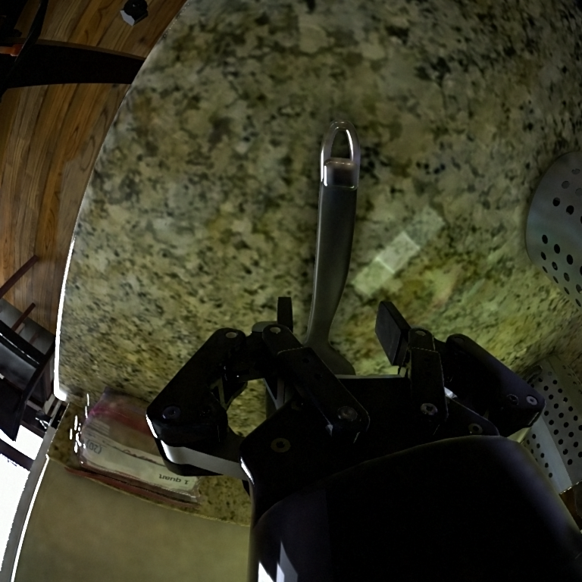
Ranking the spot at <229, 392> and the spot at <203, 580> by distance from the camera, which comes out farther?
the spot at <203, 580>
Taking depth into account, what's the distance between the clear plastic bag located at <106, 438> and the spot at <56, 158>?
50.9 in
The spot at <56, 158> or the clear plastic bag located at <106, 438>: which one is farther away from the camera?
the spot at <56, 158>
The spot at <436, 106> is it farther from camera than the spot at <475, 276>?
no
